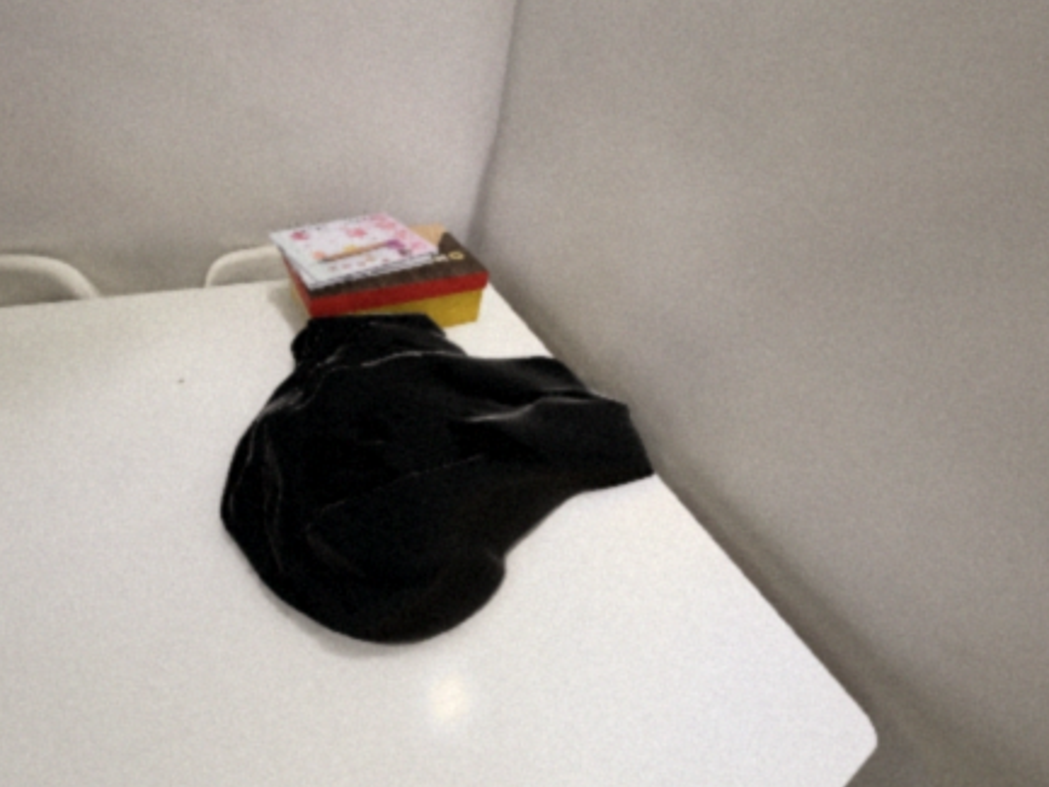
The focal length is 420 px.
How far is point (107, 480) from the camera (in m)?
0.44
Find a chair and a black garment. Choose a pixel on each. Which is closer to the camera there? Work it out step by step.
Chair: at (20, 277), depth ≈ 62.9 cm
Black garment: at (376, 432), depth ≈ 43.3 cm
Depths: 43.3 < 62.9
Closer: black garment
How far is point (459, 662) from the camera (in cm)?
37.0
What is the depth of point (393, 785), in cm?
30.7
